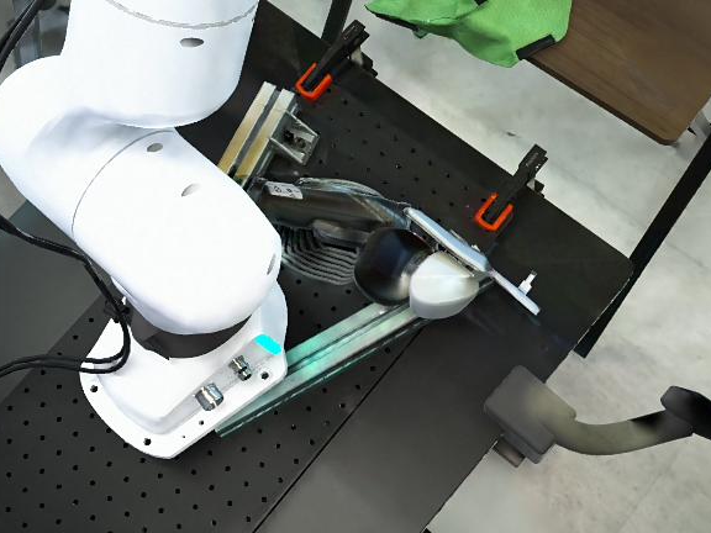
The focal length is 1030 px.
Measure the straight-line distance from pixel (x=594, y=288) to pixel (x=696, y=232).
(1) 0.847 m (2) 0.267 m (3) 0.476 m (4) 1.508 m
1
How far away does pixel (x=386, y=42) sit from the point where this was shot?
(1) 4.373 m (2) 2.059 m
2
More than 2.4 m between the camera and pixel (x=369, y=348)?
(1) No (2) Yes
1
Guess how far pixel (x=594, y=288) is from the lens.
(1) 0.596 m (2) 1.111 m
2
how far is pixel (x=109, y=285) from pixel (x=336, y=235) in real life
(1) 0.461 m (2) 0.085 m (3) 0.149 m (4) 0.262 m
4
Tell me the distance between the camera and pixel (x=417, y=337).
(1) 1.696 m (2) 2.591 m (3) 1.110 m
3
